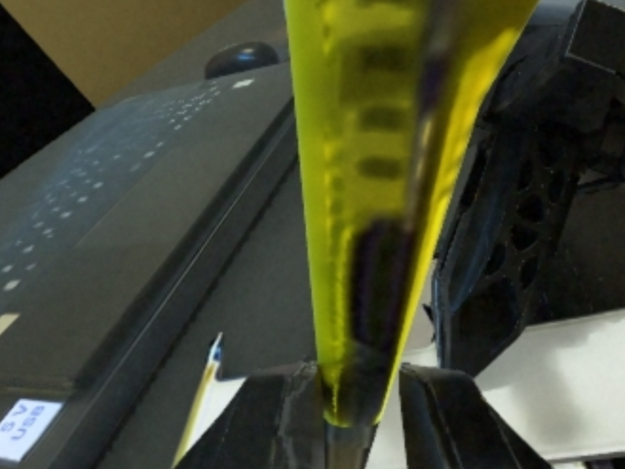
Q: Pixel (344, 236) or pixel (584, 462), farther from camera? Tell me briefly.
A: Measured from the camera, the farther of pixel (344, 236) and pixel (584, 462) is pixel (584, 462).
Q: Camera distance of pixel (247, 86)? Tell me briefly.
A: The distance between the lens and pixel (247, 86) is 44.4 cm.
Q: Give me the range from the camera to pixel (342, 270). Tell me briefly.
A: The distance between the lens and pixel (342, 270) is 6.7 cm.
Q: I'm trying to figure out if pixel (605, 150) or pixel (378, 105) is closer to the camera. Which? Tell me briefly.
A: From the camera's viewpoint, the closer of pixel (605, 150) and pixel (378, 105) is pixel (378, 105).
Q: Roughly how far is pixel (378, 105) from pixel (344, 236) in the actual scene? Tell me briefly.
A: The Euclidean distance from pixel (378, 105) to pixel (344, 236) measures 1.9 cm.
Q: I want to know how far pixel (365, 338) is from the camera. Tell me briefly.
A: The depth of pixel (365, 338) is 7.7 cm.
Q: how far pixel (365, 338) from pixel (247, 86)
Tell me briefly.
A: Taking depth into account, pixel (365, 338) and pixel (247, 86) are 40.2 cm apart.
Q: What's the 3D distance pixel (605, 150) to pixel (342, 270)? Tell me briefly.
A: Straight-line distance, pixel (605, 150) to pixel (342, 270): 10.6 cm.
